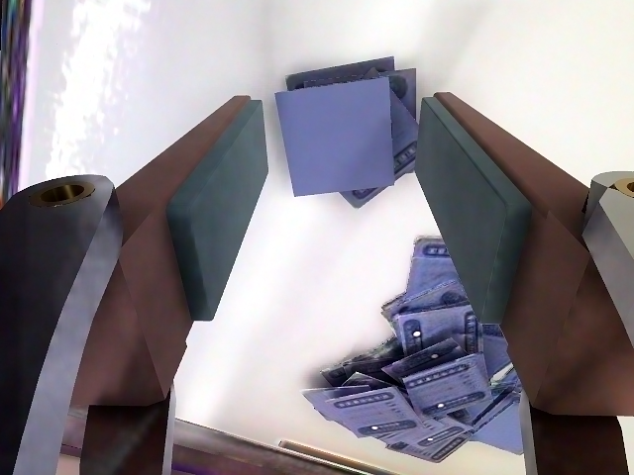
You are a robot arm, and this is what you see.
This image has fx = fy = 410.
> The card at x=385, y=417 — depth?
Roughly 17.5 cm.
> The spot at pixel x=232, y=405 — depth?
Roughly 20.3 cm.
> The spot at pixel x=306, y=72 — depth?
Roughly 12.0 cm.
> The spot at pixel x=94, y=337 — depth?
Roughly 4.5 cm.
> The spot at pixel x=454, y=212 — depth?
Roughly 7.2 cm.
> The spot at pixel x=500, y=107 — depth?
Roughly 12.5 cm.
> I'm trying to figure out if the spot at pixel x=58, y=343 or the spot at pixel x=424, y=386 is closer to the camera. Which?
The spot at pixel x=58, y=343.
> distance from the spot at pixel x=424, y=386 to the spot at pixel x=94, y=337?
Roughly 14.5 cm.
